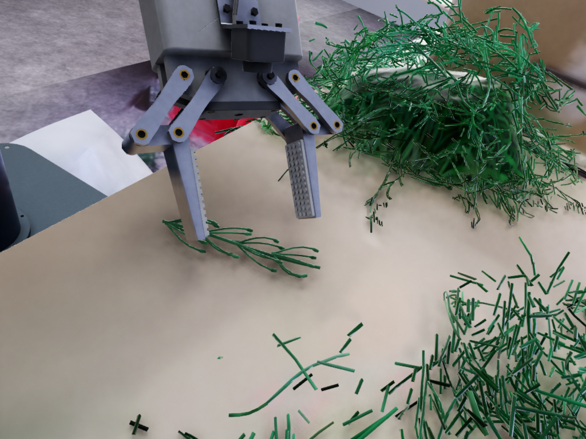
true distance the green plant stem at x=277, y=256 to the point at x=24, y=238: 805mm
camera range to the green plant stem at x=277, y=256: 280mm
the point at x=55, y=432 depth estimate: 182mm
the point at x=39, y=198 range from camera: 963mm
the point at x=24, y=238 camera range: 858mm
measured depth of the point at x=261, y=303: 262mm
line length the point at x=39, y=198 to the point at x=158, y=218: 841mm
